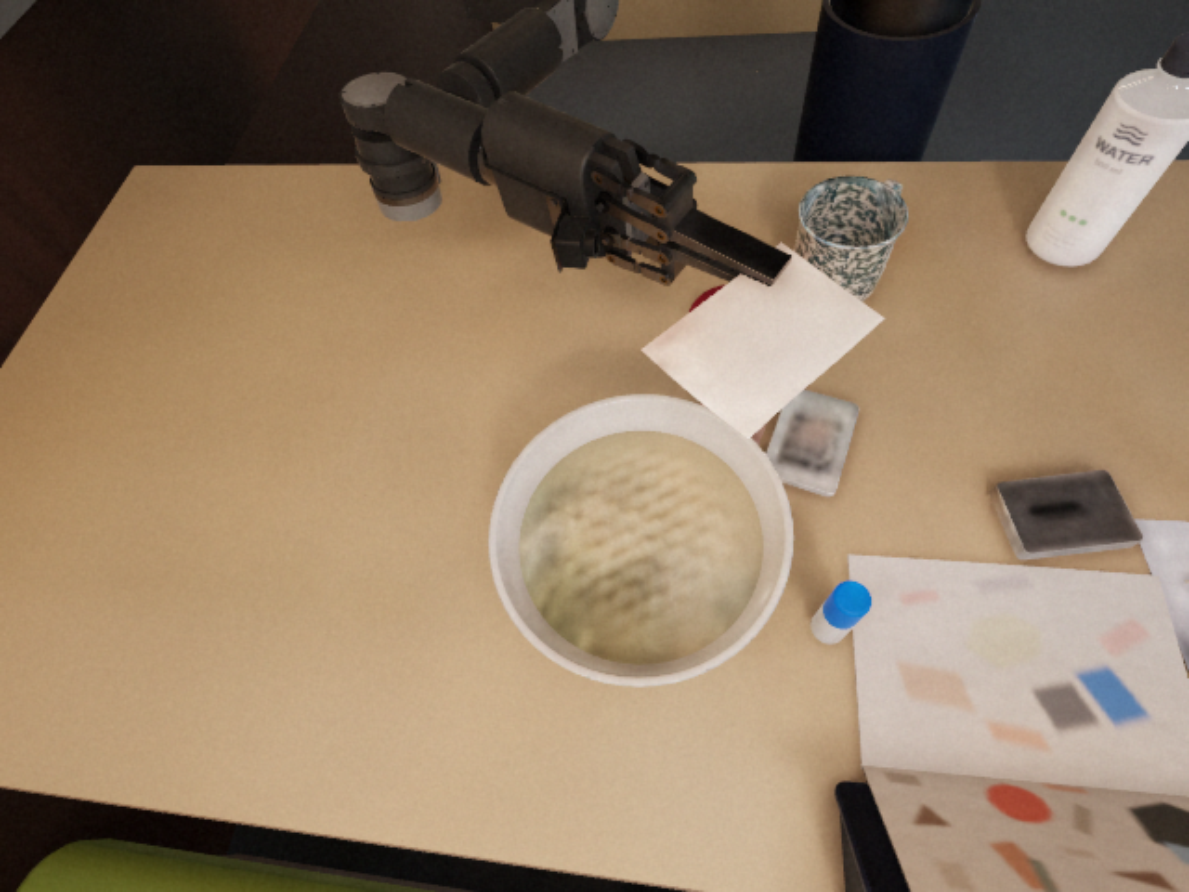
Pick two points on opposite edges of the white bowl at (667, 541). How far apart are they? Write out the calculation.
Actual span ≈ 20.3 cm
Opposite edges: (536, 436), (744, 644)
Span in pixels = √((744 − 536)² + (644 − 436)²) = 294 px
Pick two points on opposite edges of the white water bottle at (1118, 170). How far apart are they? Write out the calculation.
Actual span ≈ 6.7 cm
Opposite edges: (1077, 145), (1149, 189)
Span in pixels = √((1149 − 1077)² + (189 − 145)²) = 84 px
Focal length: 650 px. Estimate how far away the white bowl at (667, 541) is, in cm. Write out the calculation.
Distance = focal length × actual span ÷ span in pixels = 650 × 20.3 ÷ 294 = 44.9 cm
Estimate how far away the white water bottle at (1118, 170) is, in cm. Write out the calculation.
Distance = focal length × actual span ÷ span in pixels = 650 × 6.7 ÷ 84 = 51.8 cm
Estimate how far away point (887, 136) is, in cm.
84.4
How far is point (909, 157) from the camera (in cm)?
88.3
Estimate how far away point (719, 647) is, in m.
0.405
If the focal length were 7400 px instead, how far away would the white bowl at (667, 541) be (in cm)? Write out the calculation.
Distance = focal length × actual span ÷ span in pixels = 7400 × 20.3 ÷ 294 = 511.0 cm
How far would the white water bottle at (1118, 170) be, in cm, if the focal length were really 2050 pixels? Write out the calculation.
Distance = focal length × actual span ÷ span in pixels = 2050 × 6.7 ÷ 84 = 163.5 cm
